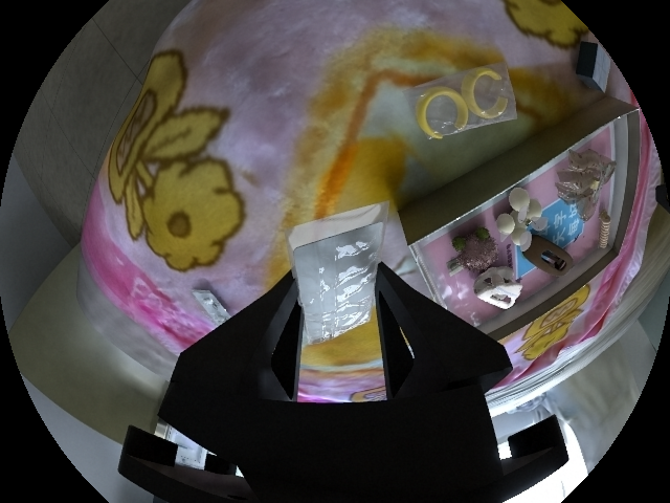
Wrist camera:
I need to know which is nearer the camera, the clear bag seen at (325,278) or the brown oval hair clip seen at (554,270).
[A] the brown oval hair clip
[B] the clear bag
B
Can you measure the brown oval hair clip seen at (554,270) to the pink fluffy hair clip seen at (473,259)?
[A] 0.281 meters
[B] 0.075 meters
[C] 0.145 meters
C
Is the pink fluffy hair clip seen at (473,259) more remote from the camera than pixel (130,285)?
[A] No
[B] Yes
A
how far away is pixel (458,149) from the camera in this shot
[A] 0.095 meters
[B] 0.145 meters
B
